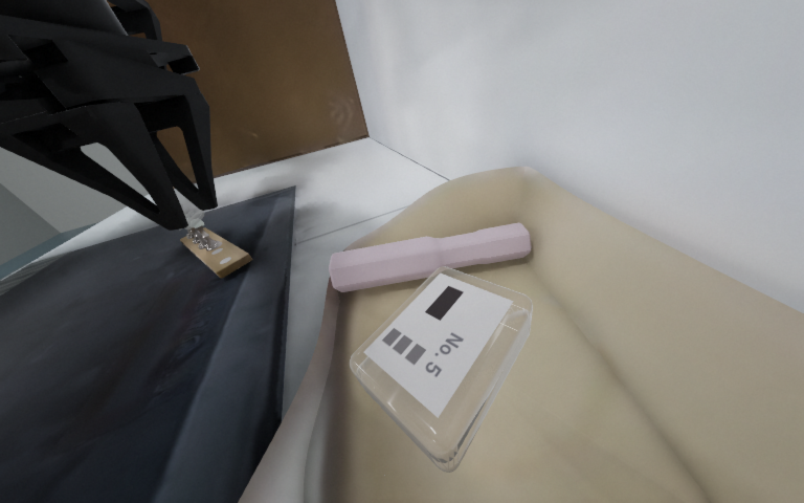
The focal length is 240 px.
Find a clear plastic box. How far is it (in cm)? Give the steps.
Location: (453, 316)
Edge pixels: (394, 421), (522, 293)
Size in the image = sqrt((522 - 394)**2 + (421 - 293)**2) = 181 px
Actual size ~ 5.5 cm
Depth = focal length * actual size / size in the image = 240 * 5.5 / 181 = 7.3 cm
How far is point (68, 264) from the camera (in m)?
0.262
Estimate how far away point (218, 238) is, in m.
0.216
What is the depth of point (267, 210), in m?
0.280
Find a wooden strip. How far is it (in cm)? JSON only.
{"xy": [215, 260], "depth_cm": 18.2}
